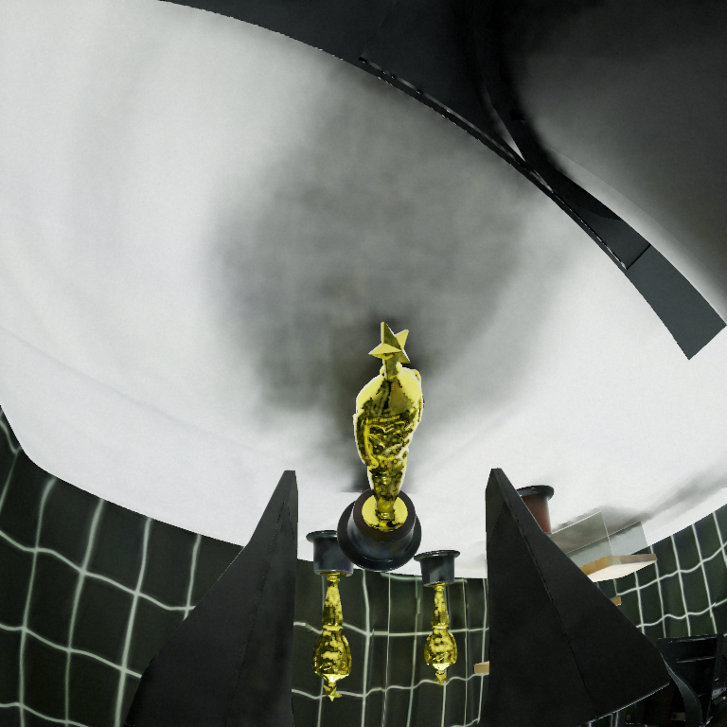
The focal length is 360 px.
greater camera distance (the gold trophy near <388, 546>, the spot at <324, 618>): the spot at <324, 618>
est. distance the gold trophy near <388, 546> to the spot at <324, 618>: 13.6 centimetres
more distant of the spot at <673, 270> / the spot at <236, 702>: the spot at <673, 270>
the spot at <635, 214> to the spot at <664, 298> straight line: 7.5 centimetres
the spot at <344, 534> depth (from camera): 19.1 centimetres
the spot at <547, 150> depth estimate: 4.7 centimetres
